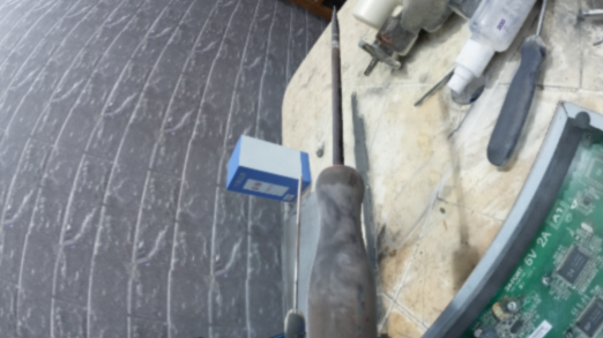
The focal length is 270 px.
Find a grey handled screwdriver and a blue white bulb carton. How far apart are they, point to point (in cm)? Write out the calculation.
Grey handled screwdriver: at (511, 122), depth: about 17.6 cm
Blue white bulb carton: at (275, 164), depth: about 43.1 cm
Offset in the image plane: about 23.0 cm
Depth offset = 43.1 - 17.6 = 25.5 cm
Total distance = sqrt(offset in the image plane^2 + depth offset^2) = sqrt(23.0^2 + 25.5^2) = 34.3 cm
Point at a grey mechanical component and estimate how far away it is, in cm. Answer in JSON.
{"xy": [410, 12], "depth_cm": 26.2}
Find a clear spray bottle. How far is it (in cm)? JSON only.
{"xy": [508, 8], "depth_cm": 17.1}
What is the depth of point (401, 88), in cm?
32.2
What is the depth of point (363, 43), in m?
0.303
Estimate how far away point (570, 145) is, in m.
0.145
